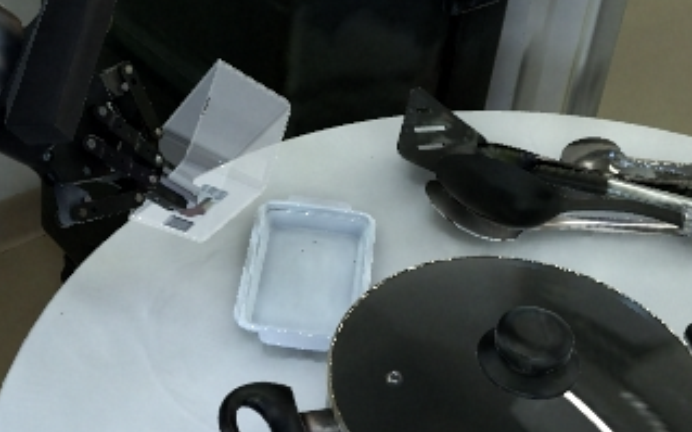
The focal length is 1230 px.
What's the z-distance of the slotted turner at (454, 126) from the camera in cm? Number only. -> 112.2
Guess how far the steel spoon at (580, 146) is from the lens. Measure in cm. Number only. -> 113.0
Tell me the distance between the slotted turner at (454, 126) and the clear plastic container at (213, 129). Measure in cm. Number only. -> 34.7
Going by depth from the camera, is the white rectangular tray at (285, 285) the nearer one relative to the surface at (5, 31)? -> no
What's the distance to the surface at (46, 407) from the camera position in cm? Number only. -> 86.4
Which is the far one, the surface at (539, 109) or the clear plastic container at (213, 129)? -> surface at (539, 109)
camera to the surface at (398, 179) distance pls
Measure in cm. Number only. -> 111.7
